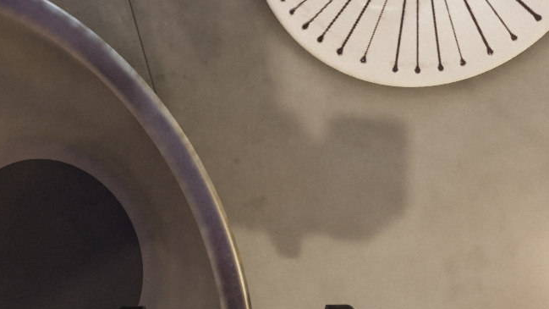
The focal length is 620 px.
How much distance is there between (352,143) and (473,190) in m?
0.041

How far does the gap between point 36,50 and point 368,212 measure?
0.117 metres

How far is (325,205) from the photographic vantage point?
0.209 meters

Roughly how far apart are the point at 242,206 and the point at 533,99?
9.9 centimetres

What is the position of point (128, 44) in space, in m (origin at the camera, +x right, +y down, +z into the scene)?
(-0.052, -0.039, 0.216)

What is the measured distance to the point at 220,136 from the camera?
0.699 ft

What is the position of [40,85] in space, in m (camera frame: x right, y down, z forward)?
(-0.078, -0.023, 0.202)

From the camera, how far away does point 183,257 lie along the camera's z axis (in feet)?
0.665

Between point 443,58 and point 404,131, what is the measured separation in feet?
0.086

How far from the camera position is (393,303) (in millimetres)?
208

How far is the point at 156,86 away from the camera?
216 millimetres

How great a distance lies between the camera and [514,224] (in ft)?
0.651

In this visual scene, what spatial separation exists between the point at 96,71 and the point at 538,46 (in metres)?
0.132

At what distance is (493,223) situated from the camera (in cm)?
20.0

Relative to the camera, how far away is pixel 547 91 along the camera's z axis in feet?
0.634

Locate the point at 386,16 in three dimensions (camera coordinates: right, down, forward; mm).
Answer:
(34, -42, 191)

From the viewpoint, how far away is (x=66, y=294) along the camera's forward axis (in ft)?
0.748

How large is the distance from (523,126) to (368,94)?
1.89 inches
